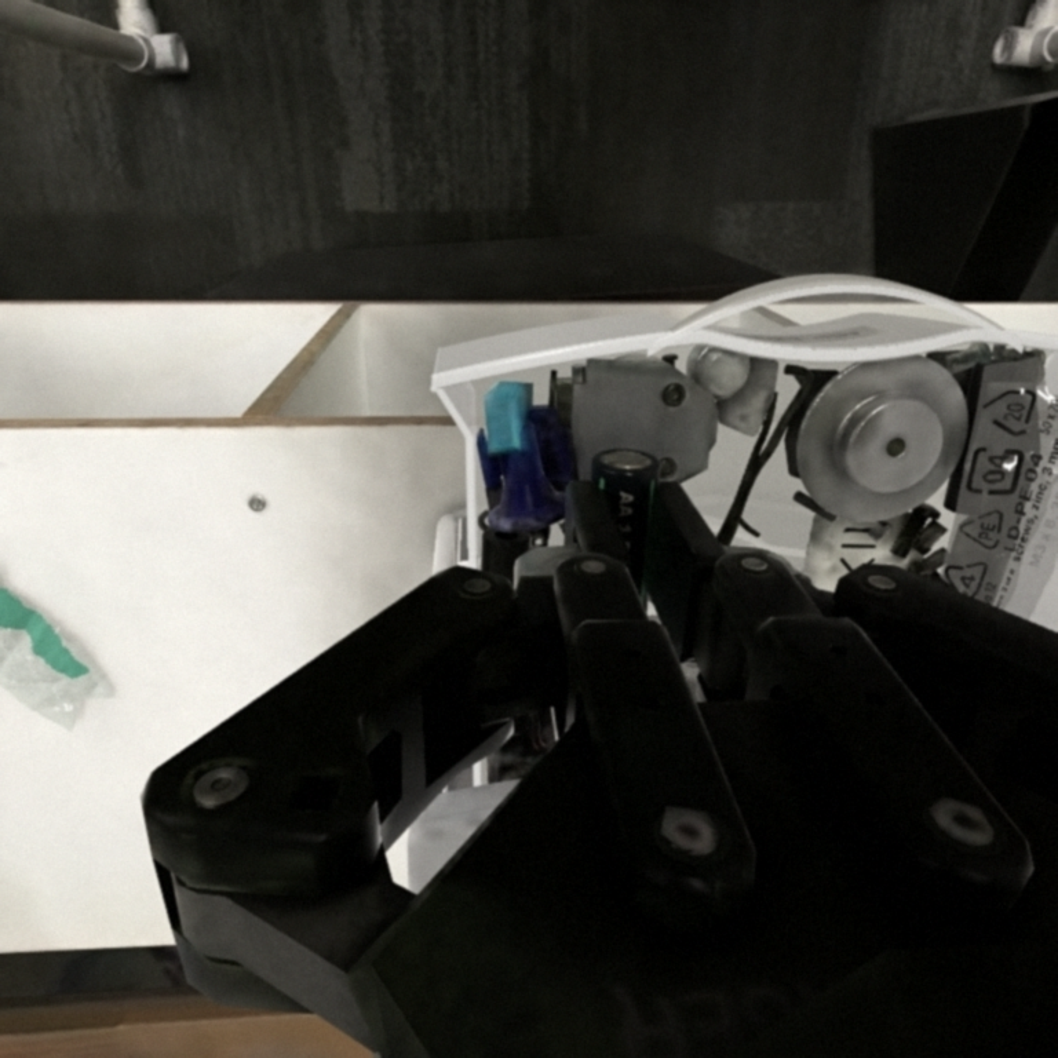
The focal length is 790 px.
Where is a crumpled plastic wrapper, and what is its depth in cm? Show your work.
Pixel: (64, 671)
Edges: (6, 691), (63, 629)
Span in the image = sqrt((63 - 6)^2 + (691 - 629)^2) = 84 px
Physical span ≈ 3.7 cm
Depth = focal length * physical span / span in the image = 790 * 3.7 / 84 = 34.8 cm
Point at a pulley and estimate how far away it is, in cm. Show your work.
Pixel: (850, 438)
Edges: (796, 450), (968, 429)
Span in the image = sqrt((968 - 796)^2 + (450 - 429)^2) = 173 px
Physical span ≈ 4.5 cm
Depth = focal length * physical span / span in the image = 790 * 4.5 / 173 = 20.5 cm
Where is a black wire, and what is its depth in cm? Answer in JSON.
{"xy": [784, 423], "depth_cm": 20.0}
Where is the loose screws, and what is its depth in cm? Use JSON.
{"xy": [922, 540], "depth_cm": 21.6}
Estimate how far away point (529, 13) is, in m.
0.974
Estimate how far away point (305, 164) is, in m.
1.031
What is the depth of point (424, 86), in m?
1.001
